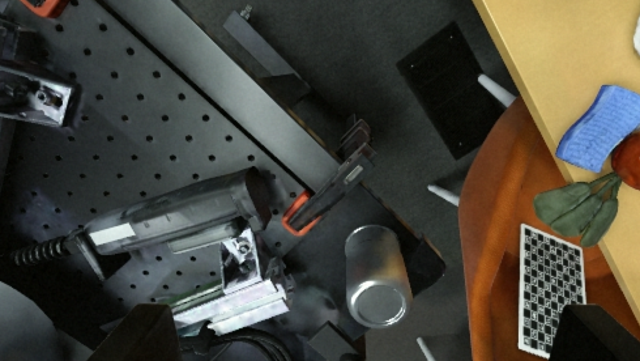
the blue sponge near (597,136) camera range	0.406m
which nearer the metal cylinder near (388,305) vs point (4,183)	the metal cylinder near (388,305)
estimated depth of point (267,245)	0.320m
point (209,226) z distance from camera	0.274m
distance camera to point (399,122)	1.174m
depth of point (291,50)	1.121m
